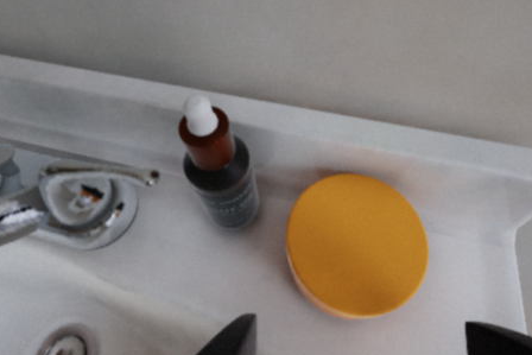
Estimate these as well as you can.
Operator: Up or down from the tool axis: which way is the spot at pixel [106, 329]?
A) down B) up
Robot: A
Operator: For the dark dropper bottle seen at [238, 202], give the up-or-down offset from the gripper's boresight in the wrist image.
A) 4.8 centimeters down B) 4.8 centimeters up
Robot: B
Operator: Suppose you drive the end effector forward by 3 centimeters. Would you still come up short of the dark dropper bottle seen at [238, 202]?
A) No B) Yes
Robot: B
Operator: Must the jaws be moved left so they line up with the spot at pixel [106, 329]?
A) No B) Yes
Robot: B
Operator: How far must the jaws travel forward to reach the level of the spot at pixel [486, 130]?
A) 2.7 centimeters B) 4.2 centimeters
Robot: B
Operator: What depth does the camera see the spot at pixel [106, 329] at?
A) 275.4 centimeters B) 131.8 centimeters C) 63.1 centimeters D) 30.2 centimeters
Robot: D
